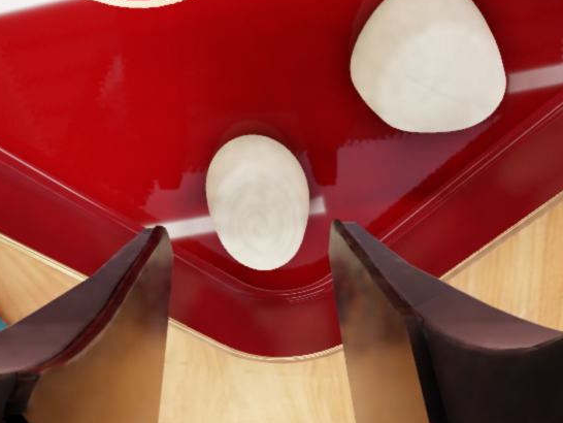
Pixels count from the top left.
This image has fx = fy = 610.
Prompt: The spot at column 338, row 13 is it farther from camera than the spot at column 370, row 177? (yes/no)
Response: No

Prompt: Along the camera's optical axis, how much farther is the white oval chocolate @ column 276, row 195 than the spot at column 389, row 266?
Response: 4 cm

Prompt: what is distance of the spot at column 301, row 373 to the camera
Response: 22 cm

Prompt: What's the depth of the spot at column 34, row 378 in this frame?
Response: 6 cm

